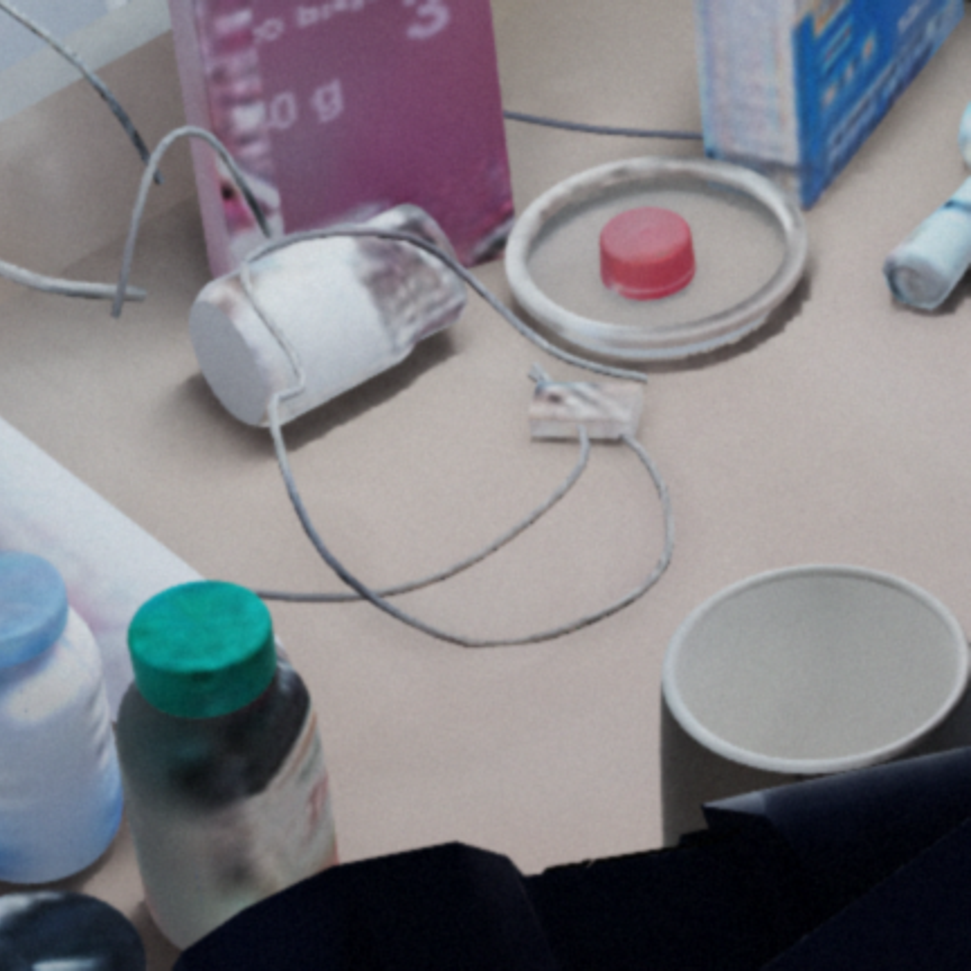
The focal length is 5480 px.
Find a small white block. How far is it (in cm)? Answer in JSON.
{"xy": [601, 405], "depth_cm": 175.9}
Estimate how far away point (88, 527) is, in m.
1.68
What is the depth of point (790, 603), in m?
1.56
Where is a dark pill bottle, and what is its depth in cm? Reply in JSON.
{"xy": [201, 864], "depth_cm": 157.1}
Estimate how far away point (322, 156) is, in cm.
179.6
